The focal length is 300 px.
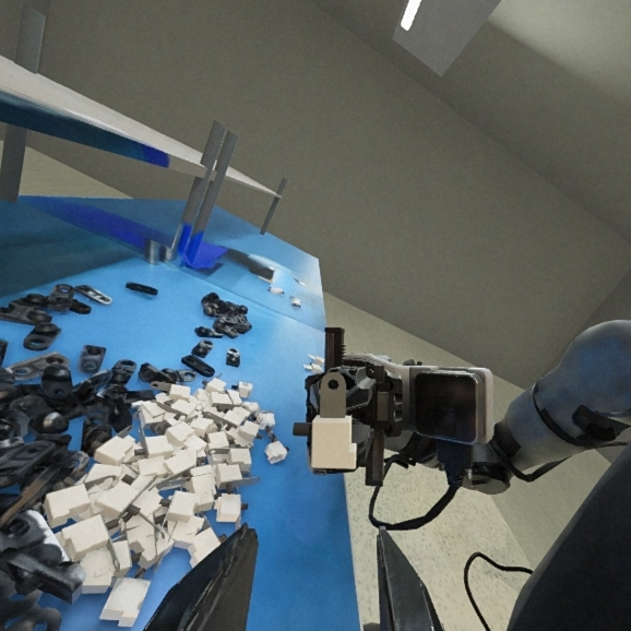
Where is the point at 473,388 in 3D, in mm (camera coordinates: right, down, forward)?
(95, 48, 161)

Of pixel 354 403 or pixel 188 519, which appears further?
pixel 188 519

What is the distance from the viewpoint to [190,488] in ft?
0.803

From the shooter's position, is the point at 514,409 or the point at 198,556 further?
the point at 514,409

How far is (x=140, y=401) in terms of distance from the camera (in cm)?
30.8

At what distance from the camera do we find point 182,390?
33.3 centimetres

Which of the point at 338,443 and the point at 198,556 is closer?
the point at 338,443

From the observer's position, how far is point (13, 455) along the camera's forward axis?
0.218 m

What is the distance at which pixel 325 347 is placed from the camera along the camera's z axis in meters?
0.195

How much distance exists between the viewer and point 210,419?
317 mm

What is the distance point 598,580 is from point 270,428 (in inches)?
11.92

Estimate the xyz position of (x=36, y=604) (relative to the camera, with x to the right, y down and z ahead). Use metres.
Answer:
(-0.144, 0.158, 0.164)

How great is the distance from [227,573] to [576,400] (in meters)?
0.258

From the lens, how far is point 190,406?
1.036 ft

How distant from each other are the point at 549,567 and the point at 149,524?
269 mm

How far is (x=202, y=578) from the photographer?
0.062 m

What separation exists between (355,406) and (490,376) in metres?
0.105
